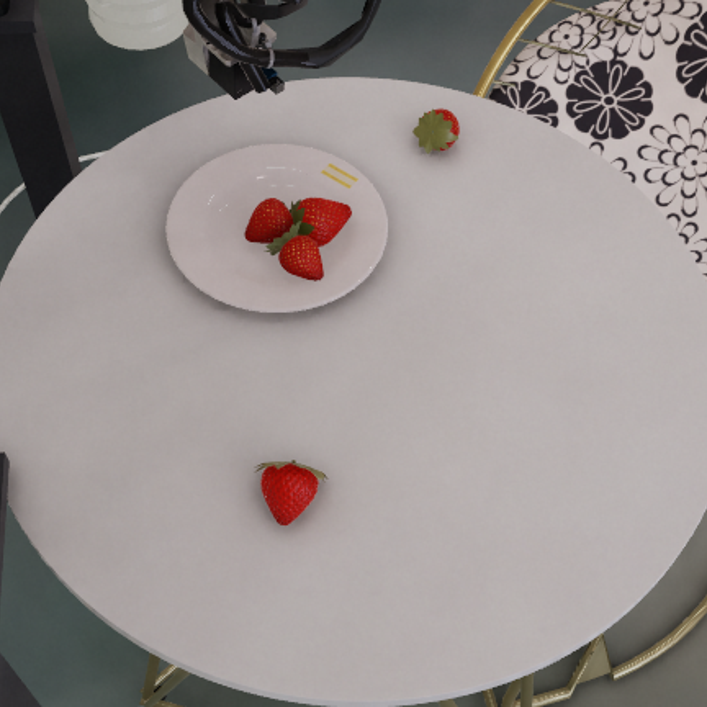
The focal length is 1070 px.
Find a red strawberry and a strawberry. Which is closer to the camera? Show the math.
Red strawberry: pixel (300, 485), depth ≈ 63.7 cm
Strawberry: pixel (297, 261), depth ≈ 73.5 cm
Depths: 63.7 < 73.5
Closer to the camera: red strawberry
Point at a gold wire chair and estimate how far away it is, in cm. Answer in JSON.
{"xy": [596, 668], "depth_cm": 129.7}
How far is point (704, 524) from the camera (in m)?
1.445
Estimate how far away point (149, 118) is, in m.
1.787
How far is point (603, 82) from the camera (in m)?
1.101
